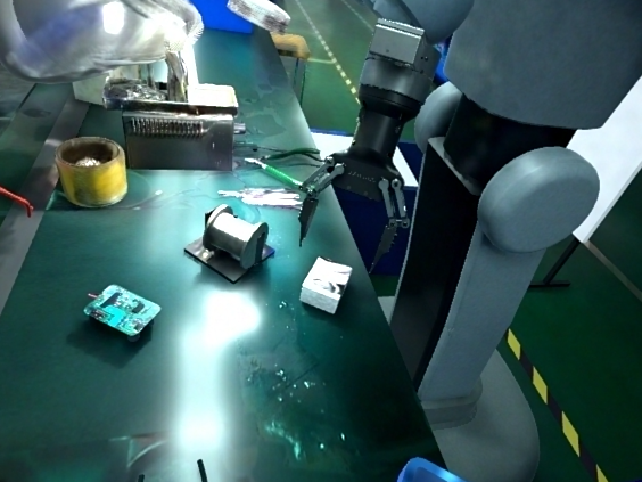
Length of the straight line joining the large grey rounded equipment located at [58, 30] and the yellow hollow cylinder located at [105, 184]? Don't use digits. Eighteen centimetres
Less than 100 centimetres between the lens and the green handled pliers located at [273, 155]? Yes
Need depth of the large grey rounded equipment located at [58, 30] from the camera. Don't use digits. Forty-nine centimetres
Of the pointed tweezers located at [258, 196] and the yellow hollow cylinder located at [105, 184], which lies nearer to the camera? The yellow hollow cylinder
